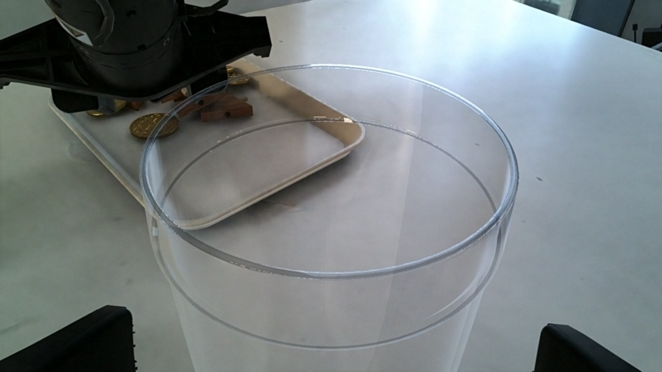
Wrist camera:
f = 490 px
Question: fingertips to the clear cup at pixel (x=336, y=220), forward component along the approach axis only?
Answer: approximately 0.069 meters

Question: In the image, to point at the point at (x=123, y=115), up or down for the end effector?
Answer: up

Question: In order to align with the point at (x=123, y=115), should the arm translate left or right?
Answer: left

Question: fingers to the point at (x=485, y=356) how far
Answer: approximately 0.156 meters

Question: How far do the fingertips need to slide left or right to match up with the point at (x=167, y=289)?
Answer: 0.096 meters left

Question: Looking at this photo, what's the depth of the point at (x=123, y=115)?
Answer: approximately 0.422 meters

Question: distance from camera to the point at (x=167, y=289)?
Answer: approximately 0.278 meters

Question: how far is the clear cup at pixel (x=336, y=220) off the gripper line vertically in the hand cam
Answer: 0.008 meters up

